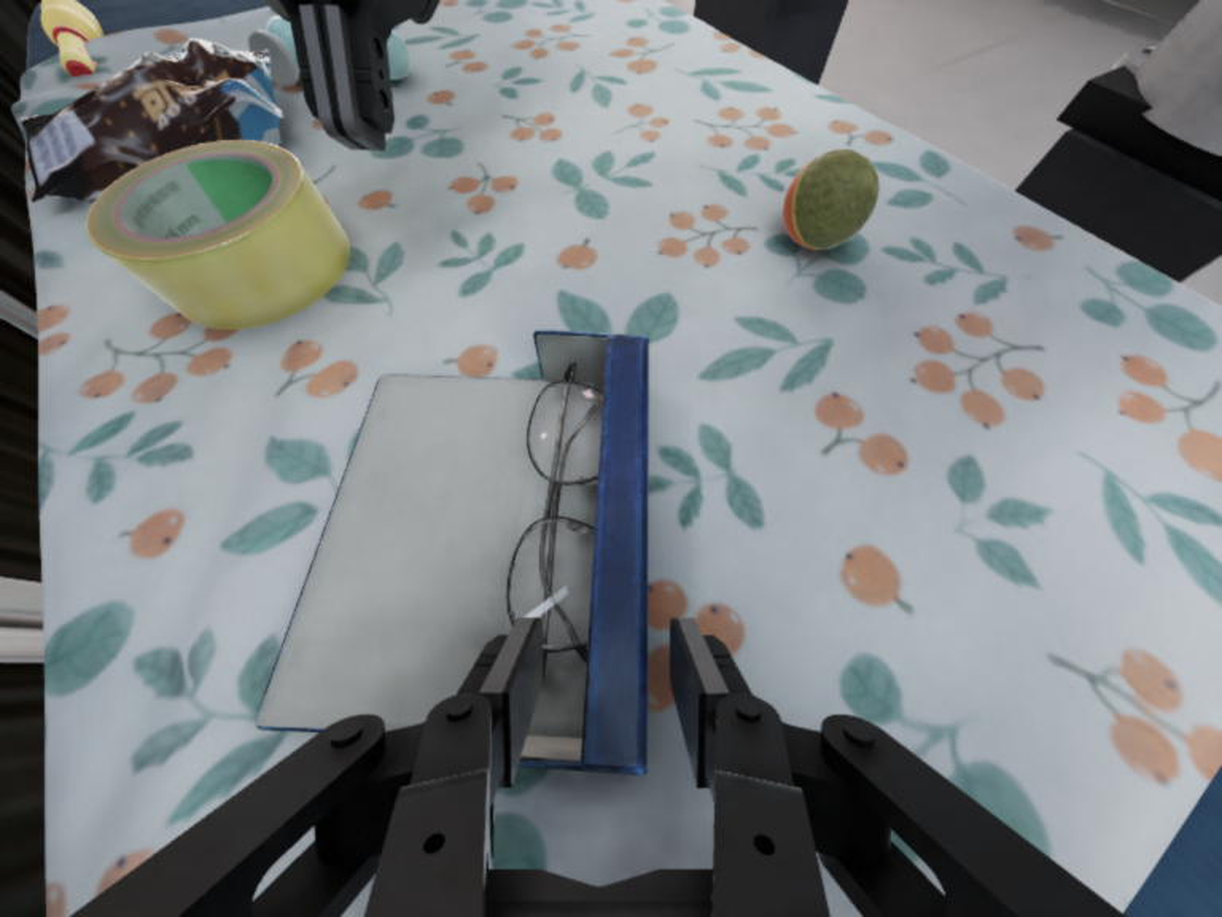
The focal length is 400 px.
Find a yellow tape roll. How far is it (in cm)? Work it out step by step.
Position in the image: (279, 249)
Edges: (164, 154), (273, 322)
Size in pixels = √((273 − 164)² + (322 − 154)²) = 200 px
Actual size ≈ 11.2 cm
Depth = focal length × actual size / size in pixels = 400 × 11.2 / 200 = 22.4 cm
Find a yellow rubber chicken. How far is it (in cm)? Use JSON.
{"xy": [66, 27], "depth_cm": 36.4}
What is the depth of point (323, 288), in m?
0.24
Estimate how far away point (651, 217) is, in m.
0.28
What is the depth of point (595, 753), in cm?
11.5
